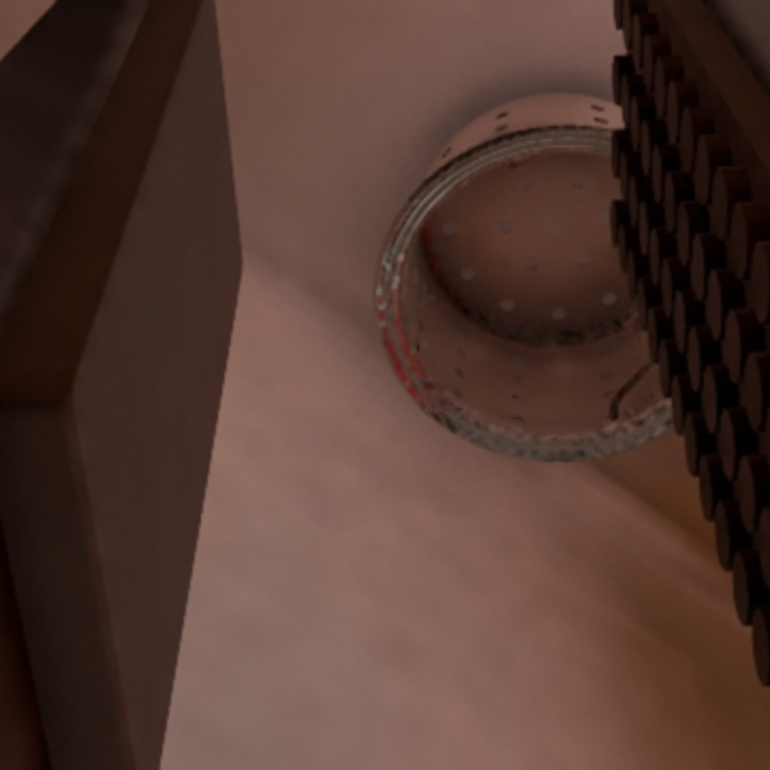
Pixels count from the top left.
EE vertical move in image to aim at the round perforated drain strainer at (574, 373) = down
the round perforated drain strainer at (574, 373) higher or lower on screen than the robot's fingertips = lower
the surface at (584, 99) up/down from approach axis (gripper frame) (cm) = down by 7.8
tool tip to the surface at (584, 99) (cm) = 25.2
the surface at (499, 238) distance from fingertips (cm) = 27.0
